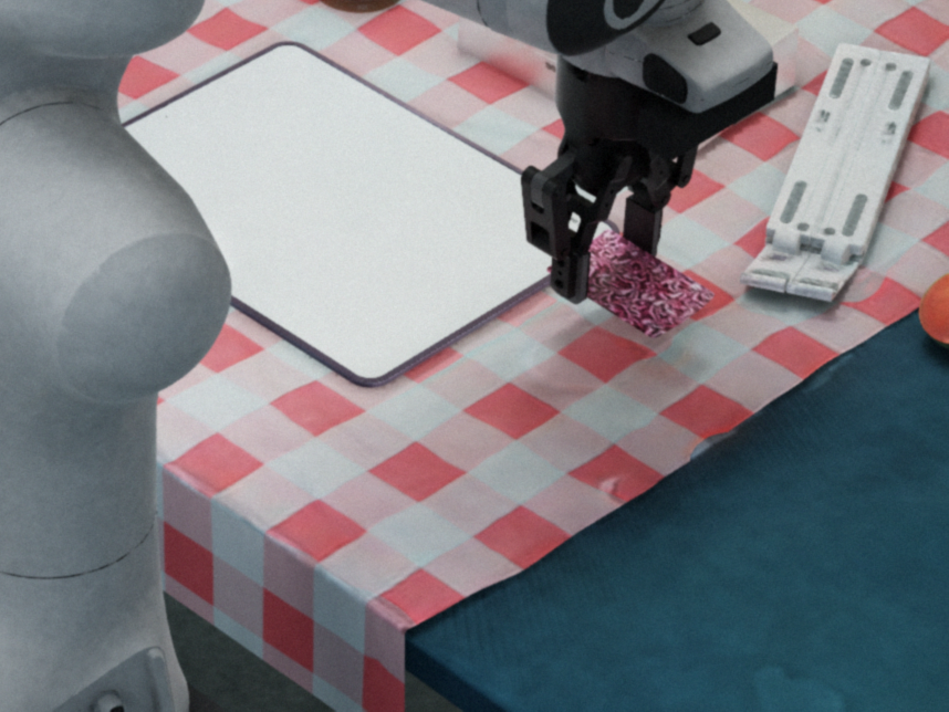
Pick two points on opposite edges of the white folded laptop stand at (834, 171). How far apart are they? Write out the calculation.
Actual size ≈ 6.5 cm
Edge pixels: (795, 154), (886, 193)
Size in pixels = sqrt((886 - 795)^2 + (193 - 154)^2) = 99 px
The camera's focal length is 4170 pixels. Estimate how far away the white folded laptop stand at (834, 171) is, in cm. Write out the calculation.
Distance from the camera = focal length * actual size / size in pixels = 4170 * 6.5 / 99 = 273.8 cm
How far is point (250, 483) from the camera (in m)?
2.375
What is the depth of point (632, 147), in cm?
242.4
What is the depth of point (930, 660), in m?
2.279
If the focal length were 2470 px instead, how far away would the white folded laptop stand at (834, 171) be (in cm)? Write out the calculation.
Distance from the camera = focal length * actual size / size in pixels = 2470 * 6.5 / 99 = 162.2 cm
